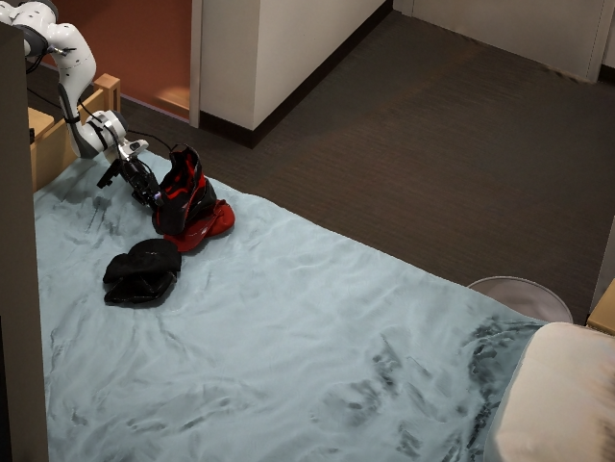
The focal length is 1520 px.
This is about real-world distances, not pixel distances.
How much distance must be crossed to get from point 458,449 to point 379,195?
2.222m

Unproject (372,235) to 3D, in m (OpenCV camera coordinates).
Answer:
(0.256, 0.017, 6.009)

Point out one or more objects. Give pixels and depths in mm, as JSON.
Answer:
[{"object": "black cap", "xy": [160, 252], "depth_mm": 4577}, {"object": "red cap", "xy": [224, 217], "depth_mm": 4725}]

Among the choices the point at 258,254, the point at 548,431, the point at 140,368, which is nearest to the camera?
the point at 548,431

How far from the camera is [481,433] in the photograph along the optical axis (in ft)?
13.608

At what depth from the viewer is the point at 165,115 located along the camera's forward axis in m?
6.519

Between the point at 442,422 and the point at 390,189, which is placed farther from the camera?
the point at 390,189

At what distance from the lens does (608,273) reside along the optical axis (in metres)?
5.469

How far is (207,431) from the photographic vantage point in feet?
13.481

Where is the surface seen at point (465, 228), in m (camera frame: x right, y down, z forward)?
(0.632, -0.010, 6.082)

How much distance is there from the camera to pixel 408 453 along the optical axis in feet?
13.440

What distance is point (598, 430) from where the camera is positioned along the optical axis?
13.168 feet

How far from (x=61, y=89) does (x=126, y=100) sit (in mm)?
2068

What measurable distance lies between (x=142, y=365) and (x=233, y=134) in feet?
7.420

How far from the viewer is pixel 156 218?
474.6 centimetres

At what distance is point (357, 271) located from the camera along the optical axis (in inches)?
182.88

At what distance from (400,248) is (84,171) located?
154.3cm

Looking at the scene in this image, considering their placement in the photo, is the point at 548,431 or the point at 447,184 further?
the point at 447,184
